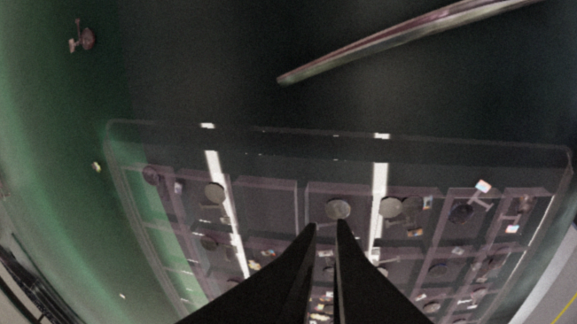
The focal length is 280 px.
Do I correct left or right to get aligned with the gridded tray @ column 261, row 179?
left

Along the approach axis, how far is the steel tweezers @ column 430, row 24 ahead of the jaws?
about 1.7 cm

How far in front of the tool tip does the round metal disc @ column 334, row 211 sit along the tool axis, ignoring sideways offset?
about 2.2 cm

Shift the hand to face the steel tweezers @ column 430, row 24: how much over and up or down?
3.7 cm to the right, then 8.2 cm up

need to line up on the point at column 76, row 214, how much each way
23.1 cm to the left, then 5.4 cm down

